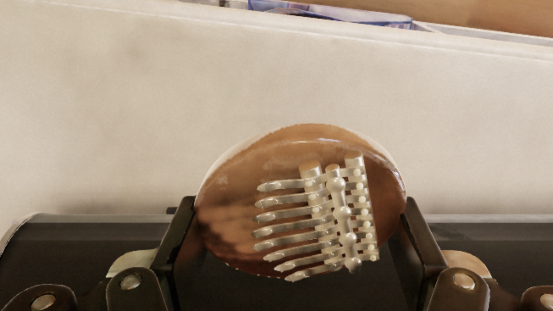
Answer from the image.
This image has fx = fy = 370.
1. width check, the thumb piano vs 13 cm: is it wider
no
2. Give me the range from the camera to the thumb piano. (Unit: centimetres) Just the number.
10.5
